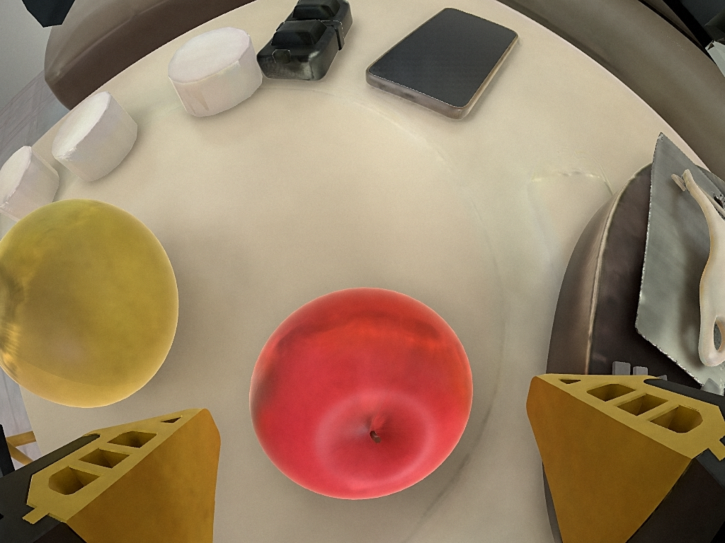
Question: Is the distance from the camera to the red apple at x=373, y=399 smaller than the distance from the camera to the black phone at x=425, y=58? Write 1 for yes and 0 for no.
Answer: 1

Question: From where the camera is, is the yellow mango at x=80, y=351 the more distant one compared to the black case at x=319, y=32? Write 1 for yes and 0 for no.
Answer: 0

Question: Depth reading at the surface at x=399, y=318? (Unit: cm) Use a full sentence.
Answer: The picture puts the surface at x=399, y=318 at a depth of 9cm.

